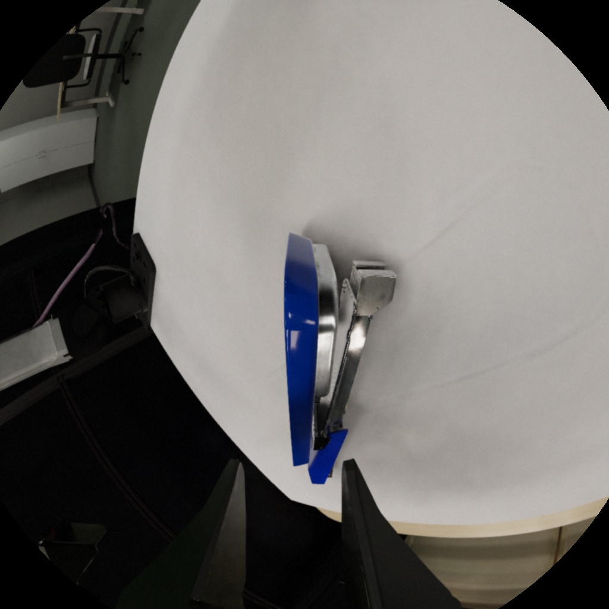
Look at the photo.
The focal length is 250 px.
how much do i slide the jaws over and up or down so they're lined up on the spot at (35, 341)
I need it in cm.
34.4 cm to the left, then 0.4 cm up
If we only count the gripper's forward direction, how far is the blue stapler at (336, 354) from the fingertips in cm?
3.5 cm
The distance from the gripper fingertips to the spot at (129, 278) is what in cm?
35.0 cm
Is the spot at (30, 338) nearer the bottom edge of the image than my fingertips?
no
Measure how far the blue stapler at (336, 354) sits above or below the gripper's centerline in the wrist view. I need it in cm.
4.6 cm up
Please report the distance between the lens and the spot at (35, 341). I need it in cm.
18.3 cm
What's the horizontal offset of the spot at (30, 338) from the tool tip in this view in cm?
35.2 cm to the left
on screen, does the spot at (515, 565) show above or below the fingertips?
below
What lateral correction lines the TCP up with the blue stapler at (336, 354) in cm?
1.9 cm to the right
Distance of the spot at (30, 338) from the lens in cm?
17.9 cm
